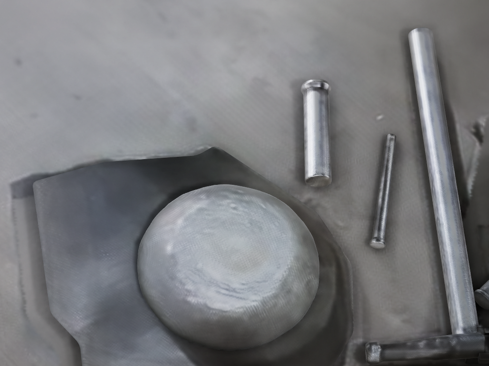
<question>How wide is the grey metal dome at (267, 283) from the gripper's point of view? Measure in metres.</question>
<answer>0.17</answer>
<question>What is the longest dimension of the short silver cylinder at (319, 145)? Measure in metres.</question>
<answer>0.11</answer>
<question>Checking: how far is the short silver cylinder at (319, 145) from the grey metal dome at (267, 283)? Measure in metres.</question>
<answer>0.18</answer>
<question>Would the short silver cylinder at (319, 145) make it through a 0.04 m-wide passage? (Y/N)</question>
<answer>Y</answer>
